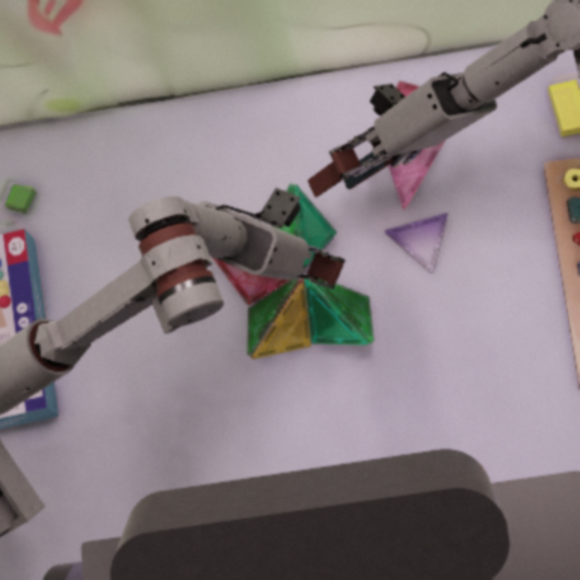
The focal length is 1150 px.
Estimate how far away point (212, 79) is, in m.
1.374
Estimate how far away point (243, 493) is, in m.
0.468
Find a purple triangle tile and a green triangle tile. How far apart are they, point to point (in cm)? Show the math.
Purple triangle tile: pixel (414, 240), depth ≈ 127.4 cm
Green triangle tile: pixel (320, 331), depth ≈ 124.2 cm
Difference across the image ≈ 14.6 cm
Depth difference = 127.4 - 124.2 = 3.2 cm
Total distance = √(difference across the image² + depth difference²) = √(14.6² + 3.2²) = 14.9 cm
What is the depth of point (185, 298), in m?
0.856
